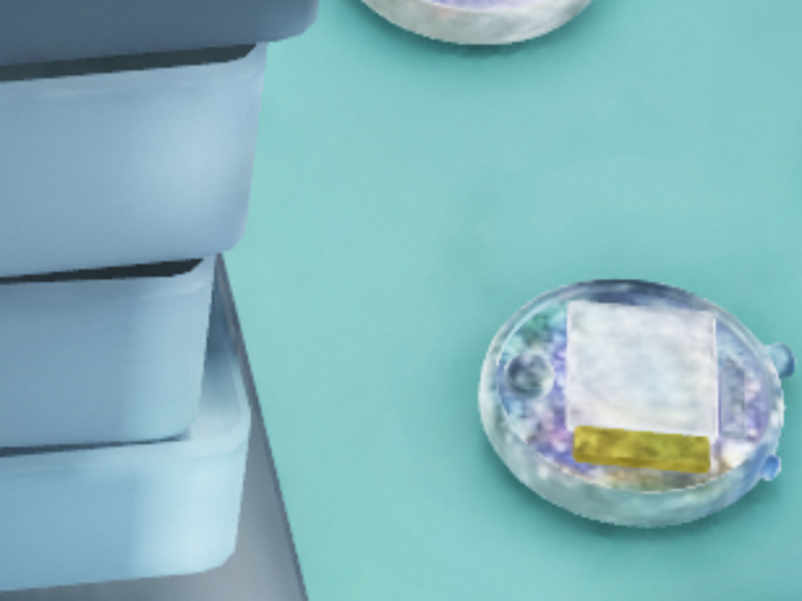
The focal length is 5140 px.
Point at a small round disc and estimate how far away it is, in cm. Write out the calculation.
Pixel: (599, 419)
Edge pixels: (480, 381), (783, 422)
Apparent size = sqrt((783 - 480)^2 + (422 - 381)^2) = 306 px
Real size: about 4.5 cm
Distance = focal length * real size / apparent size = 5140 * 4.5 / 306 = 75.6 cm
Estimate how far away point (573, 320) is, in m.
0.776
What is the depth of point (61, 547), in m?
0.549
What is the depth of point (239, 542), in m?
0.643
